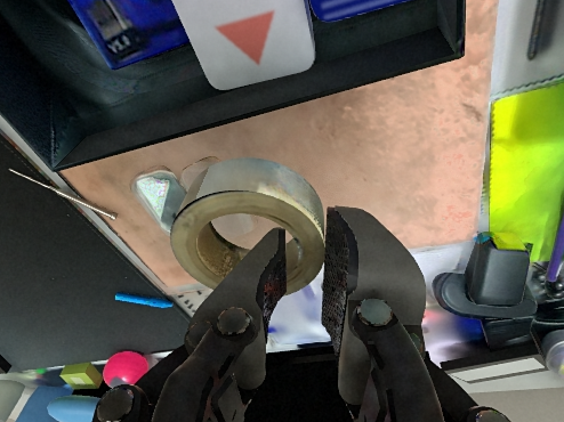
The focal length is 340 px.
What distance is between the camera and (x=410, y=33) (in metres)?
0.136

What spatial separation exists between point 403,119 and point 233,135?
10.7 centimetres

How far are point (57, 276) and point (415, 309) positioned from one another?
369mm

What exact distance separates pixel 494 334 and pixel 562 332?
62 millimetres

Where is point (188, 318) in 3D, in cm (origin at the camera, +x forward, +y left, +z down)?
(37.9, 10.5, 12.3)

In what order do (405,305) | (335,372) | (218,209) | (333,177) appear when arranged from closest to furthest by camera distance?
(405,305)
(218,209)
(333,177)
(335,372)

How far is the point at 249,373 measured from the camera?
0.094 m

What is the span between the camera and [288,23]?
129mm

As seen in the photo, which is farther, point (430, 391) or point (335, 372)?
point (335, 372)

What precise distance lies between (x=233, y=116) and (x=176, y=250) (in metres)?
0.056

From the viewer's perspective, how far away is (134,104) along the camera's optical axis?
0.163 m

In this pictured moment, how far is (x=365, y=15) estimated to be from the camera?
13.3cm

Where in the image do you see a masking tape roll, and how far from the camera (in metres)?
(235, 195), 0.109 metres

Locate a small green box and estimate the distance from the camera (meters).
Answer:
(78, 376), 0.482 meters

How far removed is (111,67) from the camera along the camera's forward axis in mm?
163

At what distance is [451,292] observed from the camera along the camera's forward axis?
0.294 metres

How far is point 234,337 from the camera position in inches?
3.19

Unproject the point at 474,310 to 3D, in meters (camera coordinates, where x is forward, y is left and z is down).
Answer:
(0.297, -0.172, 0.090)

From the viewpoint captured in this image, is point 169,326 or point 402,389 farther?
point 169,326
